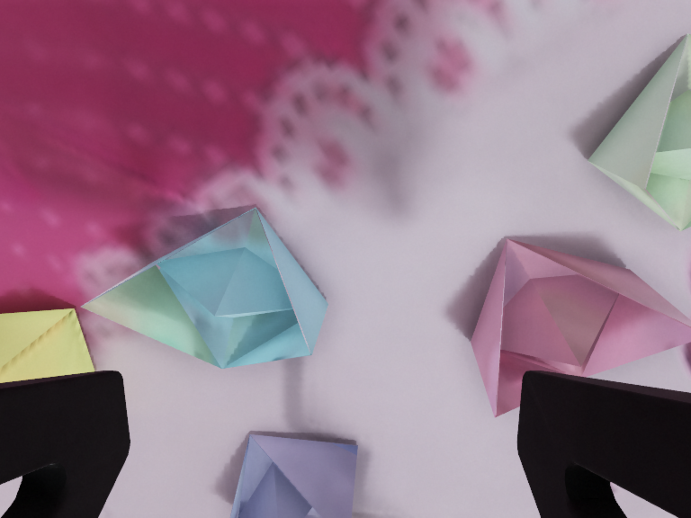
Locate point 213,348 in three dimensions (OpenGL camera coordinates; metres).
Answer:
(-0.041, -0.028, -0.130)

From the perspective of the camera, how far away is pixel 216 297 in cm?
10.5

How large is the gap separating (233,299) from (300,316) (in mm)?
19

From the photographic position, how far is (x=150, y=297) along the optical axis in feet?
0.379

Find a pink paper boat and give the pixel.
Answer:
(542,295)

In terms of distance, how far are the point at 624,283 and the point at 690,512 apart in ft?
0.277

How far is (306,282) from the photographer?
0.117 m

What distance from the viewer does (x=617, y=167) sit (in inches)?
3.81

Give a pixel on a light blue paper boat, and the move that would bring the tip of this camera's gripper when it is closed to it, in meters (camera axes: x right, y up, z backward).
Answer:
[205, 305], offset (-0.031, 0.013, -0.036)

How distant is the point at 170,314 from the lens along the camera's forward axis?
0.394 feet

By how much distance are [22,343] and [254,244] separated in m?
0.065

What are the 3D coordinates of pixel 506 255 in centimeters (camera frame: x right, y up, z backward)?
(4.4, 0.1, -11.4)

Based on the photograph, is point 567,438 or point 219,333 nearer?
point 567,438

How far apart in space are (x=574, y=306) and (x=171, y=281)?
113 millimetres

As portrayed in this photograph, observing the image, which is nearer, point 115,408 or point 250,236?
point 115,408

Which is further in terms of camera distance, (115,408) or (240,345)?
(240,345)

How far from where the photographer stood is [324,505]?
0.125 metres

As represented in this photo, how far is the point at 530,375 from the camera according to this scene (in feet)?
0.205

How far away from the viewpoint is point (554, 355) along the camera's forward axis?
10.7 centimetres
